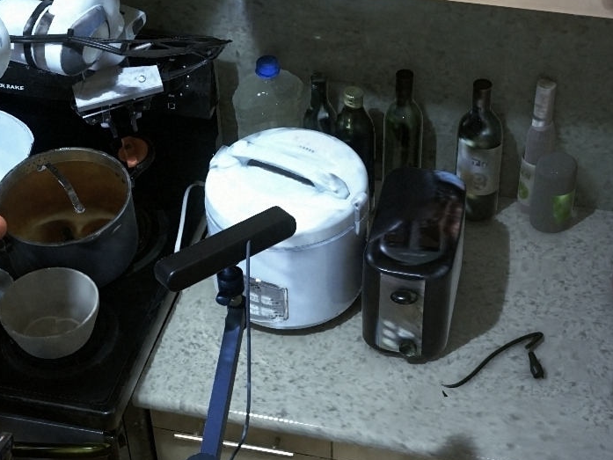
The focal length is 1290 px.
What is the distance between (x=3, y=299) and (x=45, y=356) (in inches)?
4.42

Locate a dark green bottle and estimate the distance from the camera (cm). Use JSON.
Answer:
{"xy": [481, 175], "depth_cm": 223.4}

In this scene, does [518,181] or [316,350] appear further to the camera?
[518,181]

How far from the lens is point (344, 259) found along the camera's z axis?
2032 mm

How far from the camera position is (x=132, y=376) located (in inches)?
78.78

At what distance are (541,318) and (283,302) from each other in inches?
17.11

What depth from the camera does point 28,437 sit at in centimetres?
201.7

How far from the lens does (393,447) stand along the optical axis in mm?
1955

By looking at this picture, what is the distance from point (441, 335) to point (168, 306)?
45.8cm

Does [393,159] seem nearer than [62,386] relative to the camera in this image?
No

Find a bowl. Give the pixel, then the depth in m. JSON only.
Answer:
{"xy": [56, 310], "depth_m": 2.072}

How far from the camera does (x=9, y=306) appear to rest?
201.6 cm

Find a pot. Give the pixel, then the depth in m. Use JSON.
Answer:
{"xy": [101, 252], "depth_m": 2.075}

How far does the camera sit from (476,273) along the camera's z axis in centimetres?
221.5

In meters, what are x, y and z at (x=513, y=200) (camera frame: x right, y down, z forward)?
(0.378, -0.055, 2.353)

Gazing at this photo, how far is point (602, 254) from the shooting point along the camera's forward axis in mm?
2242

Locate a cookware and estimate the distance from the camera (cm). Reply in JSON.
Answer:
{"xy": [62, 206], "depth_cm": 205.6}

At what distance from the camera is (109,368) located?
6.618ft

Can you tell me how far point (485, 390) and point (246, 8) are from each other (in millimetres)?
769

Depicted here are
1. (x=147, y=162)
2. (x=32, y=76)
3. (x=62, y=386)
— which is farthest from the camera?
(x=32, y=76)

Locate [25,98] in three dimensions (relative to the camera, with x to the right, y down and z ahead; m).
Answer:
(-0.514, -0.242, 2.352)

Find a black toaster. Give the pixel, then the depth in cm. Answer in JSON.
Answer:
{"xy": [430, 226], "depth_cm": 201.5}
